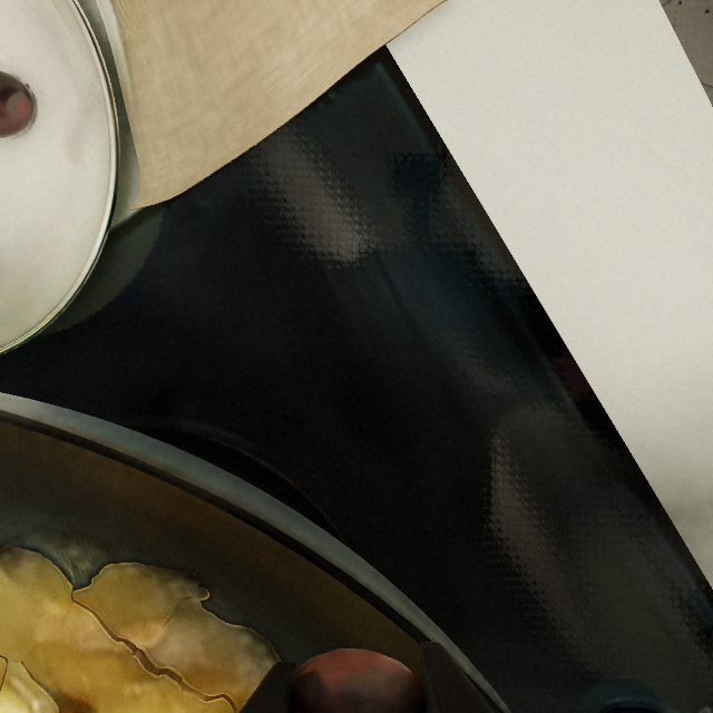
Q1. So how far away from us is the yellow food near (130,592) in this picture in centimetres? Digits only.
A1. 24.0

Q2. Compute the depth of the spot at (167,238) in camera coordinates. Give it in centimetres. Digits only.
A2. 27.2

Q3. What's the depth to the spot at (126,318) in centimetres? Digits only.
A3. 28.2

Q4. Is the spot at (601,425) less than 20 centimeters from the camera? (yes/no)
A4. no

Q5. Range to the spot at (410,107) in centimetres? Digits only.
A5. 25.1

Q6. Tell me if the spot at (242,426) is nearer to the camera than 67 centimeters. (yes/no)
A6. yes

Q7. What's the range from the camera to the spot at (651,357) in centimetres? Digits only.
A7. 27.1

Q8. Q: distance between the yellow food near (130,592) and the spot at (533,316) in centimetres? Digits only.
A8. 18.5

